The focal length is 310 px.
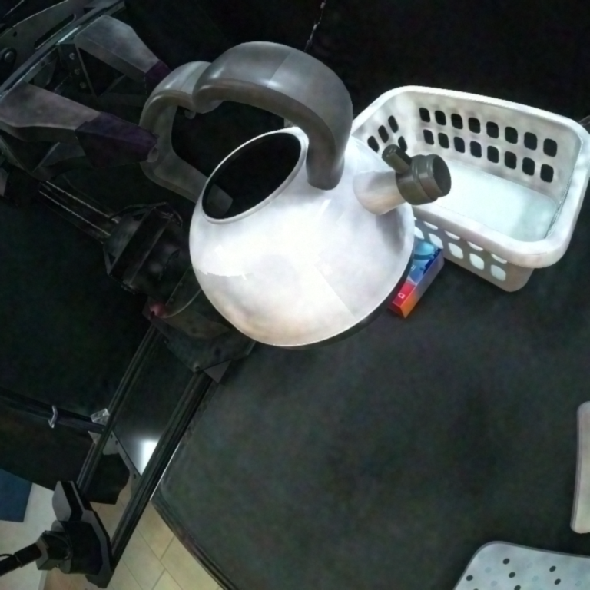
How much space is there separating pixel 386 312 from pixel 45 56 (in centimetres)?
35.9

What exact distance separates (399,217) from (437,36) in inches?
16.17

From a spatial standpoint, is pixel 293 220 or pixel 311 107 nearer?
pixel 311 107

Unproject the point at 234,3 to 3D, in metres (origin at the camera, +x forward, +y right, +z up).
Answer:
(0.366, -0.109, 0.527)

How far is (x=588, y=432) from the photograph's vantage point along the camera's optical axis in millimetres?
97

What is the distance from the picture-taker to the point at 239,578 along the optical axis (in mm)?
243

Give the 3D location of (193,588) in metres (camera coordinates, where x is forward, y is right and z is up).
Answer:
(0.888, -0.465, -1.354)

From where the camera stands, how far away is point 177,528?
1.019 feet

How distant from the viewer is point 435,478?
0.221m

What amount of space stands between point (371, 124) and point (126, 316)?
0.496 meters

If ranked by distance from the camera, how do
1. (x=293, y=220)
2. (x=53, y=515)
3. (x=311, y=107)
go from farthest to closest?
(x=53, y=515), (x=293, y=220), (x=311, y=107)

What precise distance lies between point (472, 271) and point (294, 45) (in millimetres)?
487

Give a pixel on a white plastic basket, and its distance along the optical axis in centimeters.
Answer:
(511, 219), 28.8 centimeters

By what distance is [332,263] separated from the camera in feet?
0.361

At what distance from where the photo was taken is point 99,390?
451mm

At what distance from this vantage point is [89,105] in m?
0.341

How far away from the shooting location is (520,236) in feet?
0.900

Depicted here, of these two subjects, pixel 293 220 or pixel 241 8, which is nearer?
pixel 293 220
